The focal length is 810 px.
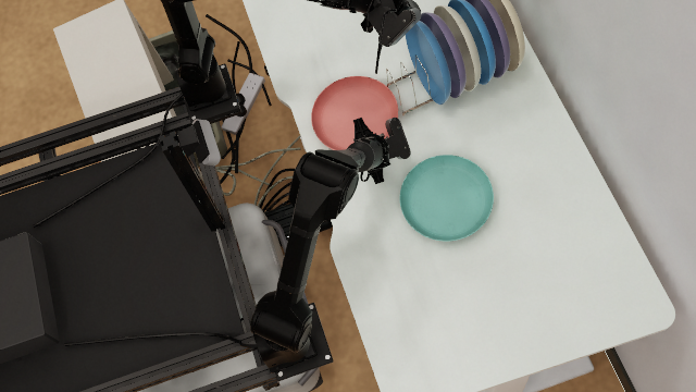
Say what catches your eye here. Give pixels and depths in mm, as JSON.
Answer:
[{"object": "green plate", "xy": [426, 203], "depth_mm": 1761}]

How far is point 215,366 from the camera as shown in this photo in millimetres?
2160

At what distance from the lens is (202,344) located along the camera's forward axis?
5.269 ft

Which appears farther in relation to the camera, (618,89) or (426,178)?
(426,178)

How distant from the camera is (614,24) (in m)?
1.458

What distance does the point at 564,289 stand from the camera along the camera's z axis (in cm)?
165.5

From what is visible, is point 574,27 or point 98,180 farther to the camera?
point 98,180

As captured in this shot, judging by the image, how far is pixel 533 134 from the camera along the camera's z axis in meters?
1.795

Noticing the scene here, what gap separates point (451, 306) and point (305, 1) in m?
0.848

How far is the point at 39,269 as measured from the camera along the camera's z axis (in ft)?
5.456

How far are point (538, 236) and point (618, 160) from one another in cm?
23.0

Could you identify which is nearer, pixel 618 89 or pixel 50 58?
pixel 618 89

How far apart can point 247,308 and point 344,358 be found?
2.836 ft

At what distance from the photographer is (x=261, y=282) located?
223.4 centimetres

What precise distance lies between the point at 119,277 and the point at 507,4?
98.7 cm

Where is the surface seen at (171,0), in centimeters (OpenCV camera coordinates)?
(-32.1, -35.5, 147.6)

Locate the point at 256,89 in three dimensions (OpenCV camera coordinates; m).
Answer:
(-0.318, -0.367, 2.810)

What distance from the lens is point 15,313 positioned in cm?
159.6
